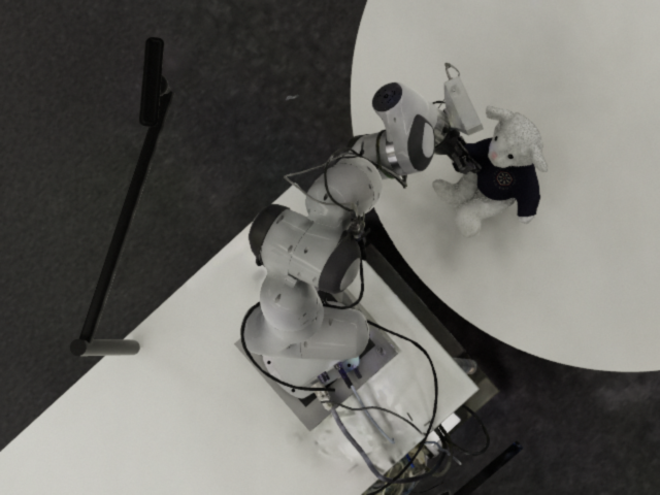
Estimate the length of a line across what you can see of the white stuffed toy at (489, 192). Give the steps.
True size ≈ 28.6 cm
Edge pixels: (461, 232), (536, 126)
Size in the image = √((536 − 461)² + (232 − 126)²) = 130 px
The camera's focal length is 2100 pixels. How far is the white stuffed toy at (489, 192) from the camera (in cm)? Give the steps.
Depth = focal length × true size / size in the image = 2100 × 28.6 / 130 = 462.0 cm
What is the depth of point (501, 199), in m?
4.42
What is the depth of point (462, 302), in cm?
451.7
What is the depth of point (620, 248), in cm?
447.0
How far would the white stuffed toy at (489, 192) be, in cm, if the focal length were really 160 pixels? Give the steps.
Depth = focal length × true size / size in the image = 160 × 28.6 / 130 = 35.2 cm
